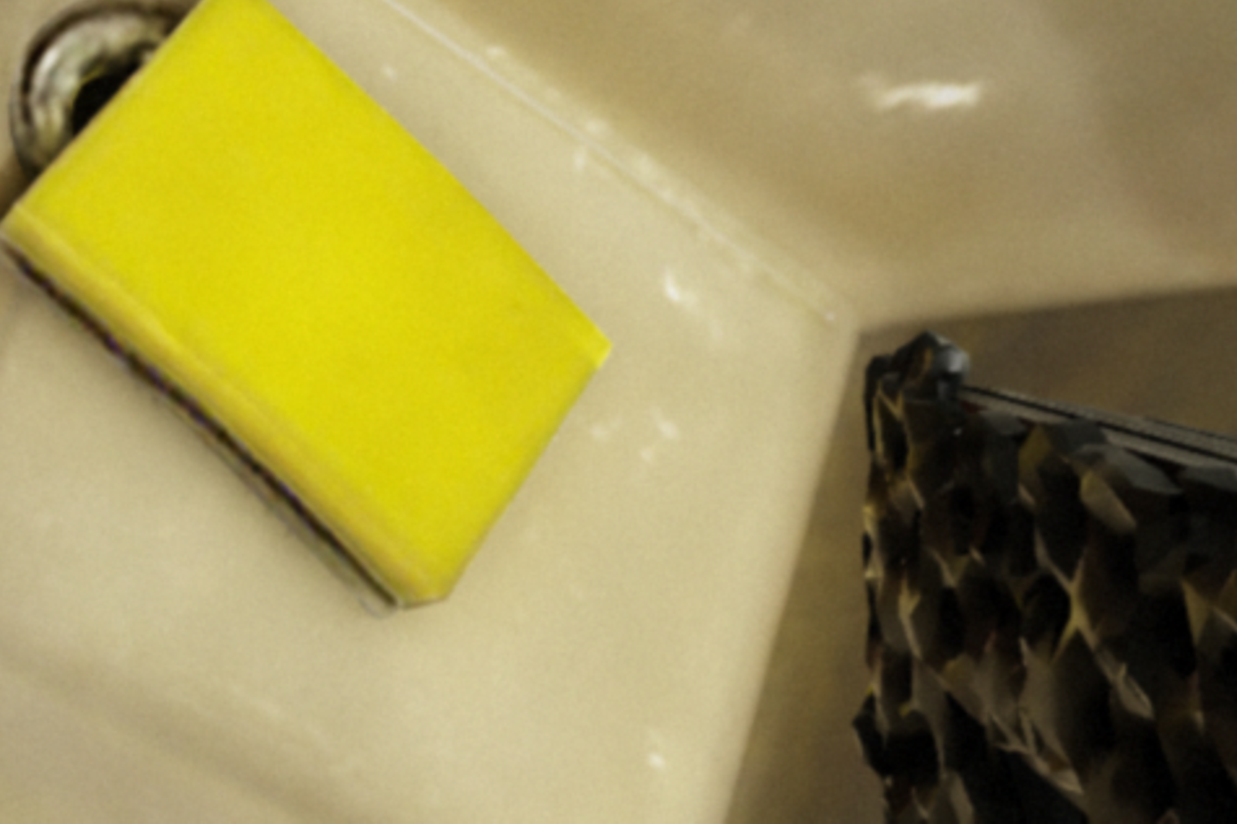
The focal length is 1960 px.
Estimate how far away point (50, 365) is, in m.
0.40
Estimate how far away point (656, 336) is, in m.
0.47
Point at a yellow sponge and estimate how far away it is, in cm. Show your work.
Location: (196, 250)
Opposite edges: (106, 106), (517, 492)
Size in the image = sqrt((517 - 106)**2 + (492 - 106)**2) = 564 px
Physical size ~ 11.8 cm
Distance = focal length * physical size / size in the image = 1960 * 11.8 / 564 = 41.0 cm
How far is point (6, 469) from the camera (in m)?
0.39
